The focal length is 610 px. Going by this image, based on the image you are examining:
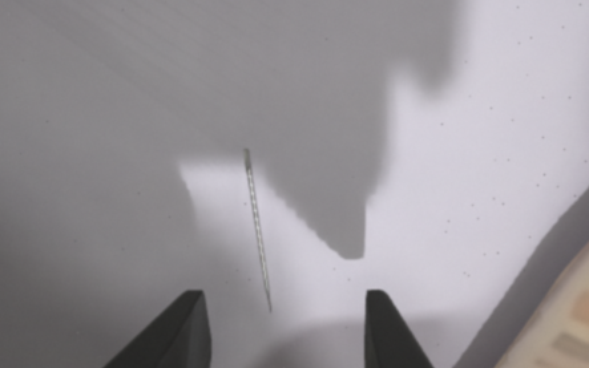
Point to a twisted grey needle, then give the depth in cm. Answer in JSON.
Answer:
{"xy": [258, 235], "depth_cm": 10.9}

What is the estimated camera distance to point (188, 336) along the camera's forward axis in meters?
0.091

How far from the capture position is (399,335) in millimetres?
82

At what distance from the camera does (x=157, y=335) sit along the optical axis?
0.277ft

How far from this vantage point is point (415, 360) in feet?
0.246

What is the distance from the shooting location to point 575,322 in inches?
4.27

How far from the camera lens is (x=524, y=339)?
0.112 m

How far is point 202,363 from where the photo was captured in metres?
0.101

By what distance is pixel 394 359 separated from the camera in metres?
0.076
